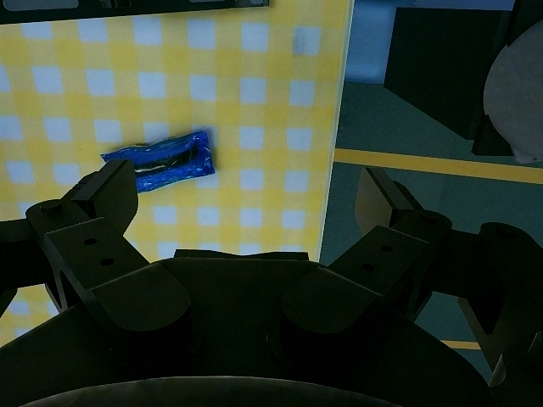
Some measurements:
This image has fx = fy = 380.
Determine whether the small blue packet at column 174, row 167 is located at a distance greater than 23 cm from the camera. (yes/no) yes
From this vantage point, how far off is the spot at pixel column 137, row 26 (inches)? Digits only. 15.3
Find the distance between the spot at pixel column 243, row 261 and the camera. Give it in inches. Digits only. 3.3
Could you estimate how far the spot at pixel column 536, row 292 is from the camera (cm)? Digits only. 7.9
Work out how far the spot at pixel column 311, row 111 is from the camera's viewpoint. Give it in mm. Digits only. 436
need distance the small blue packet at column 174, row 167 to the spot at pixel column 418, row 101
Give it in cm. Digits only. 39.7
